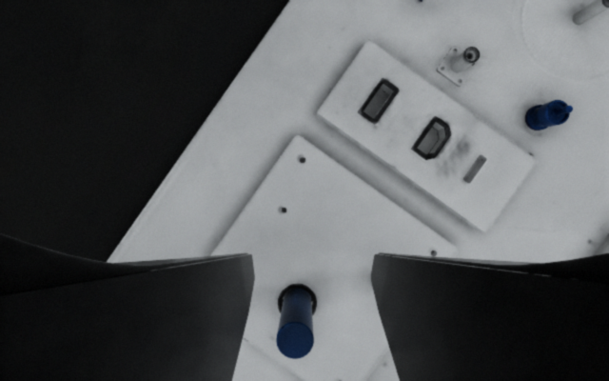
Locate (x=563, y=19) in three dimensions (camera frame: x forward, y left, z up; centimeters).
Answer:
(17.5, -15.1, 9.9)

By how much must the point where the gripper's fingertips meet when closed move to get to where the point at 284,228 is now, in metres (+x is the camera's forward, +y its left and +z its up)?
(0.066, 0.014, 0.004)

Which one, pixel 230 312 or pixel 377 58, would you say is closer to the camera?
pixel 230 312

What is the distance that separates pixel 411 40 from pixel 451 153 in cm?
7.0

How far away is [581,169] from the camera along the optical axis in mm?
177

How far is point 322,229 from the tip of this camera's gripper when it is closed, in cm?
6.7

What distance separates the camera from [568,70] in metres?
0.176

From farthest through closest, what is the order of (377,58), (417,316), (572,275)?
(377,58) > (417,316) > (572,275)

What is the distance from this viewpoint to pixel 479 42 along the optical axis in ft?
0.576

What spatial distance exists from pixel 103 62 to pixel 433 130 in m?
0.202

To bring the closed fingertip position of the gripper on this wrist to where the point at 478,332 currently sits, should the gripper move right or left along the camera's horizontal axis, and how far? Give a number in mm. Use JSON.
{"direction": "right", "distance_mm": 22}

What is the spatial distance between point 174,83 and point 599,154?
0.255 m

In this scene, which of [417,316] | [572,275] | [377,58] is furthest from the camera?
[377,58]

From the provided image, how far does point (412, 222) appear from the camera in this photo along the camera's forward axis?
0.168 meters

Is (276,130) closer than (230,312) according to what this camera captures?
No

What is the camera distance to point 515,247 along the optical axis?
7.00 inches

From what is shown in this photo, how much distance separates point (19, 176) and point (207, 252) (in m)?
0.124

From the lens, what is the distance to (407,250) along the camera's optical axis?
0.553 feet

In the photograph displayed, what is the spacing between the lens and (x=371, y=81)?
0.167 m

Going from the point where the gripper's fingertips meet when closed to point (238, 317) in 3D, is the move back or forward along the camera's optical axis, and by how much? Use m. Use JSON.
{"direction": "back", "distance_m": 0.021}

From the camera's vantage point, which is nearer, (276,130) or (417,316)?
(417,316)

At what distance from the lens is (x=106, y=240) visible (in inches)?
7.23

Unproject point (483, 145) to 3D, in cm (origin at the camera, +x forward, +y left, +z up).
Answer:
(16.8, -10.0, 2.5)

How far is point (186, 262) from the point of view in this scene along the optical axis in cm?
5.0

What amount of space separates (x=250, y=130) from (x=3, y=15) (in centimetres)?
16.5

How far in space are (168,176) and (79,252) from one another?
7.4 cm

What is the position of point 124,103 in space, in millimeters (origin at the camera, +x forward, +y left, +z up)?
(182, 109, 53)
